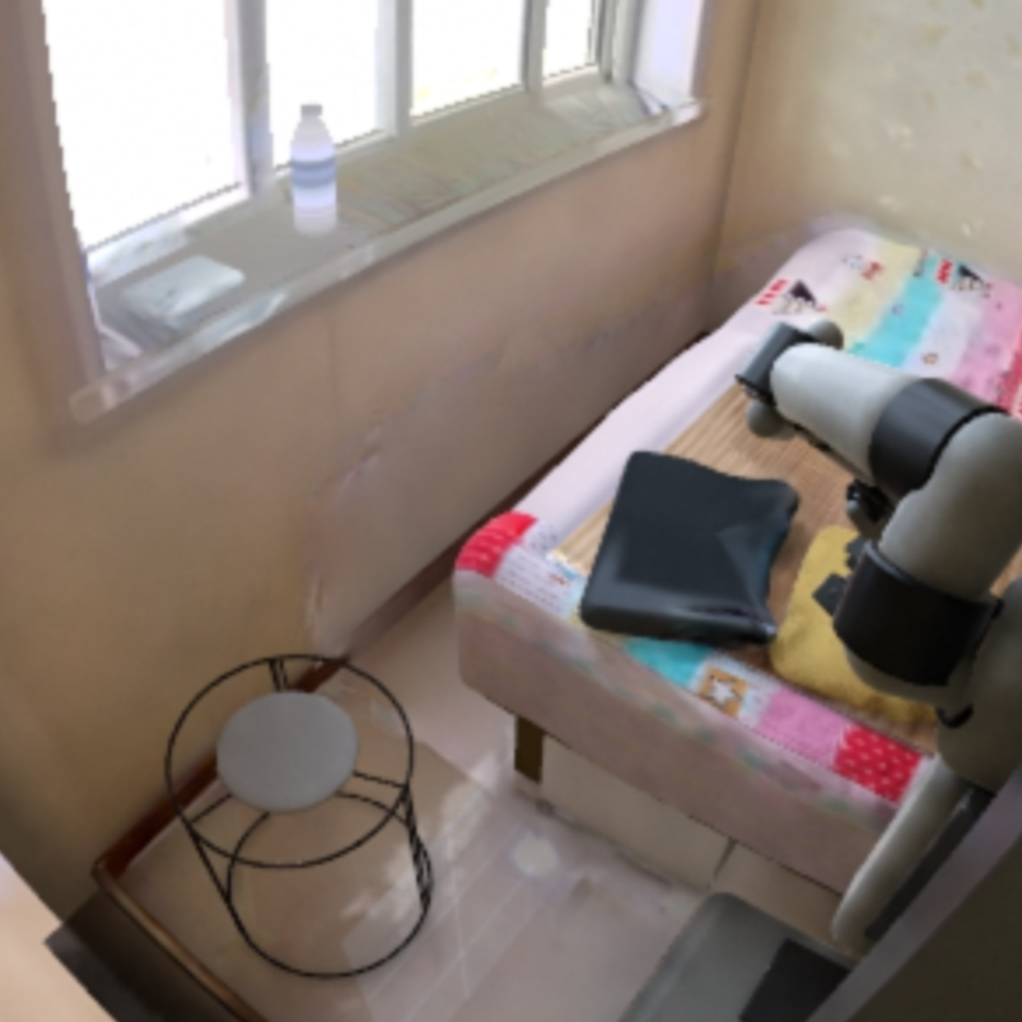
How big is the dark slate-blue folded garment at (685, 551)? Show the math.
Physical size ≈ 23.5 cm
Opposite edges: (602, 536), (769, 567)
Apparent size = √((769 - 602)² + (567 - 536)²) = 170 px
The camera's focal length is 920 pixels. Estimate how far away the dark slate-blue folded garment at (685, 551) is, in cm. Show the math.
Depth = focal length × physical size / apparent size = 920 × 23.5 / 170 = 127.2 cm
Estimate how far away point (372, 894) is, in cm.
137.9
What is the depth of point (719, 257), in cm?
257.2
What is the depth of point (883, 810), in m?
1.042
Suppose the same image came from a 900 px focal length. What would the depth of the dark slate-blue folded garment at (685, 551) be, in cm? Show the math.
Depth = focal length × physical size / apparent size = 900 × 23.5 / 170 = 124.4 cm
